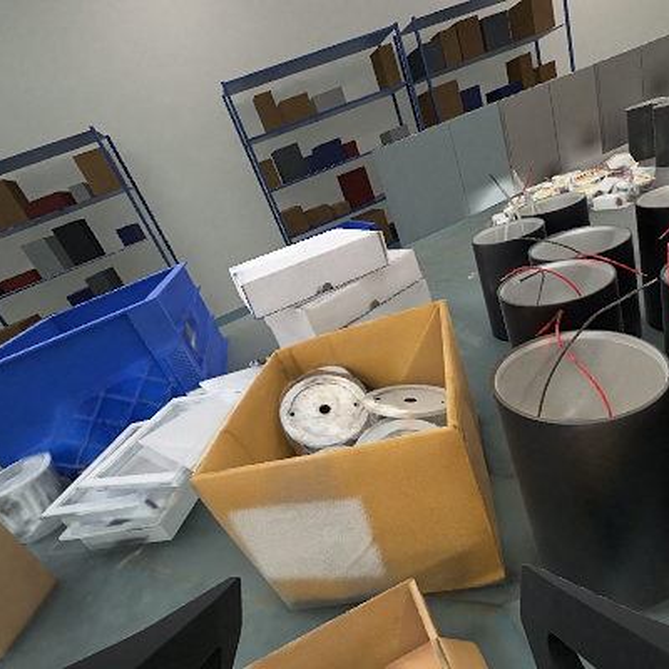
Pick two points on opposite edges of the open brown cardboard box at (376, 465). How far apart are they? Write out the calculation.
True size ~ 21.4 cm
Edge pixels: (207, 508), (481, 439)
Size in the image = sqrt((481 - 207)**2 + (508 - 439)**2) = 283 px
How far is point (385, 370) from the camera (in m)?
0.441
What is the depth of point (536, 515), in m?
0.263
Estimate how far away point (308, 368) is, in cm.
45.7
